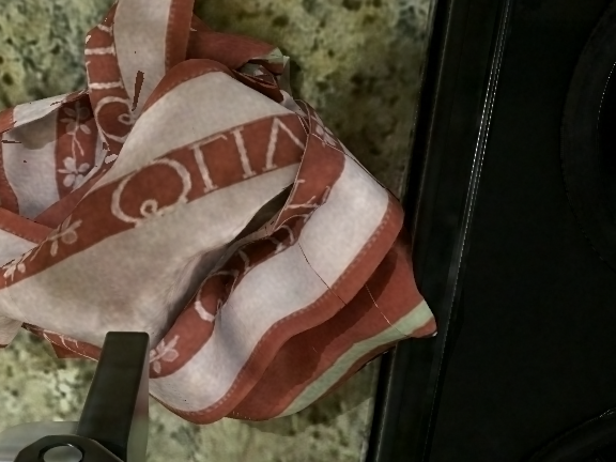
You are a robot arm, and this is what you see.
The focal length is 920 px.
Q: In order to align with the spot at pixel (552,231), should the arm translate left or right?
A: right
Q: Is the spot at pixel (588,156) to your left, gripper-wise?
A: no
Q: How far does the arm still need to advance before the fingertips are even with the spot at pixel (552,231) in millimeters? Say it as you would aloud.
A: two hundred twenty-three millimetres
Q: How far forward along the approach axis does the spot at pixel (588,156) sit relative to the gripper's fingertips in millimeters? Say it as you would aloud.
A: two hundred fifteen millimetres
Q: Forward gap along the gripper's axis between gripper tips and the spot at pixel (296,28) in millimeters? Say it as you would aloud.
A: two hundred ninety-five millimetres
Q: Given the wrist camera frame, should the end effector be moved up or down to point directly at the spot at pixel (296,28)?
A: up
